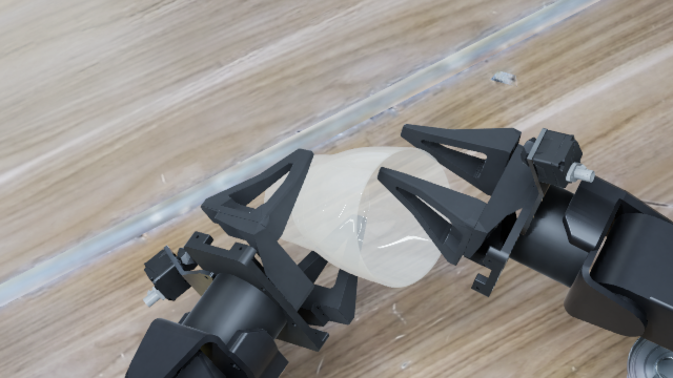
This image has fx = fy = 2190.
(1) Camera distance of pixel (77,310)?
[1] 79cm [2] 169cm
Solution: [2] 169cm
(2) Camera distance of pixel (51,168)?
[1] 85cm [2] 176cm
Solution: [2] 176cm
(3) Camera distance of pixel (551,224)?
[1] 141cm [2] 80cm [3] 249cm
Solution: [1] 141cm
